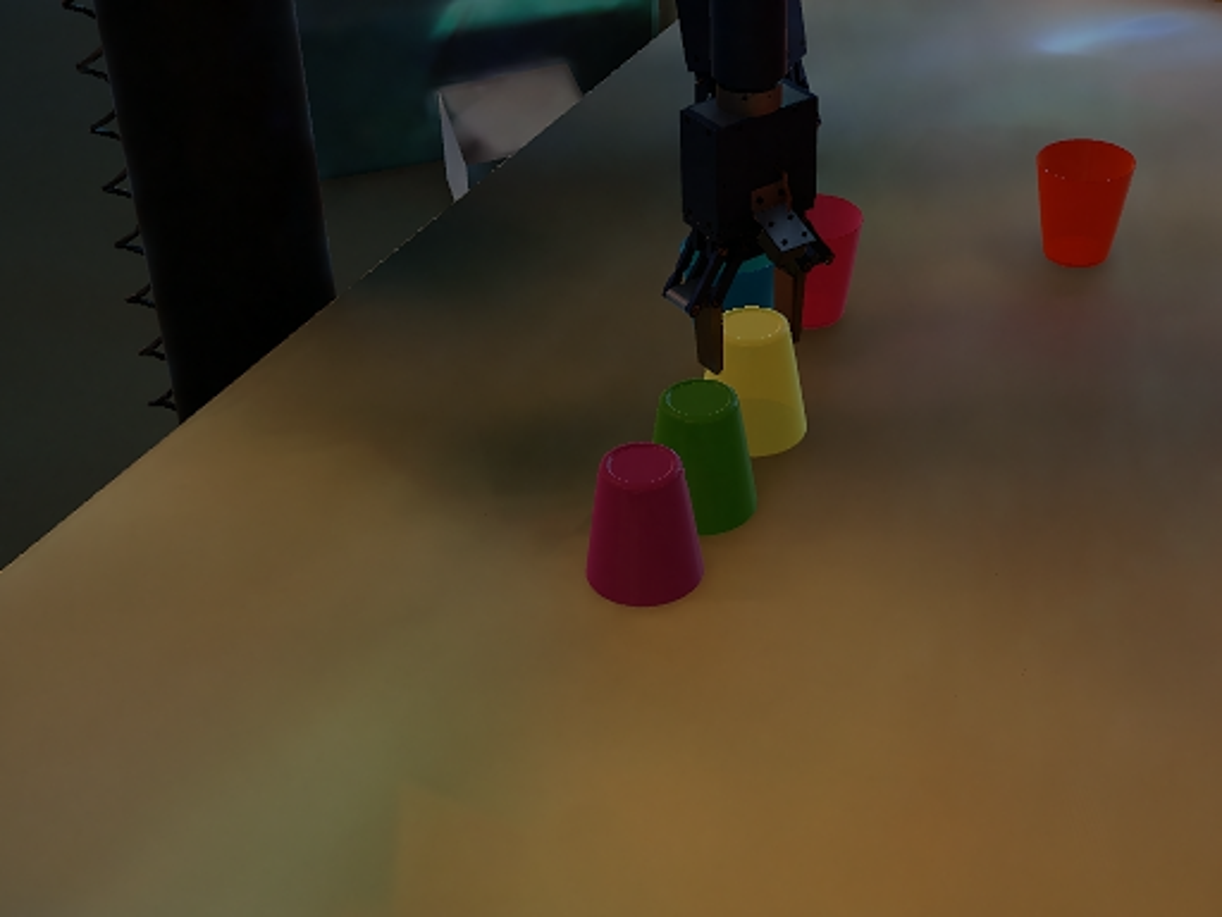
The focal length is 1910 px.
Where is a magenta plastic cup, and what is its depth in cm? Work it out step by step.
Pixel: (621, 567)
Edges: (644, 442), (644, 605)
Size in pixels = 605 - 442 = 163 px
Physical size: about 10.4 cm
Depth = focal length * physical size / size in pixels = 1910 * 10.4 / 163 = 121.9 cm
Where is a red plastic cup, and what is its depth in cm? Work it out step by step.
Pixel: (1072, 213)
Edges: (1085, 138), (1085, 266)
Size in pixels = 266 - 138 = 128 px
Physical size: about 10.6 cm
Depth = focal length * physical size / size in pixels = 1910 * 10.6 / 128 = 158.2 cm
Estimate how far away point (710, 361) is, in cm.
130.9
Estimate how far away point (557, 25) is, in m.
3.314
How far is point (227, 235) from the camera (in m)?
1.586
